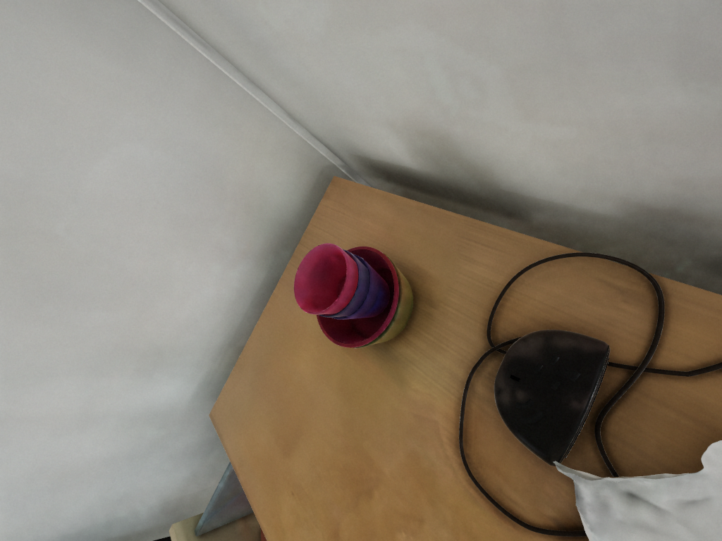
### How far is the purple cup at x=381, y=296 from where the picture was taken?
~34.2 cm

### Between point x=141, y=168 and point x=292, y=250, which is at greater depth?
point x=292, y=250

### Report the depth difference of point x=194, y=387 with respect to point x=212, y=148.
~15.8 cm

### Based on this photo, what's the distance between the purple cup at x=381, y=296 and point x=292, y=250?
~32.9 cm

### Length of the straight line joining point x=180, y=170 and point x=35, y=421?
~43.0 cm

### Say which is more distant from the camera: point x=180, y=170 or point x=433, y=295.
point x=180, y=170

